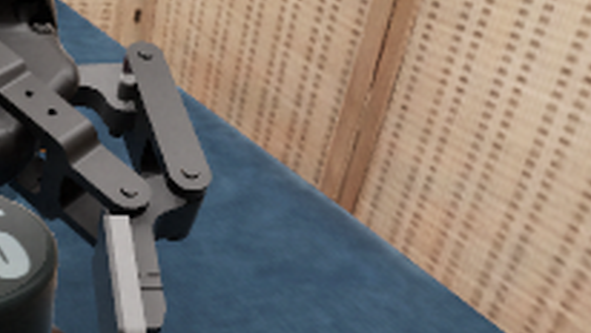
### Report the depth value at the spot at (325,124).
Around 1.057m.

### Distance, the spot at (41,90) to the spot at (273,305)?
Around 0.228m.

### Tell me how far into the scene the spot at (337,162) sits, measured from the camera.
Around 1.044m.

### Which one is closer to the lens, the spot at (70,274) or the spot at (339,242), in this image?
The spot at (70,274).

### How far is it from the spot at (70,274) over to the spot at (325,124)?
Around 0.672m.

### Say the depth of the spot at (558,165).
Around 0.797m.

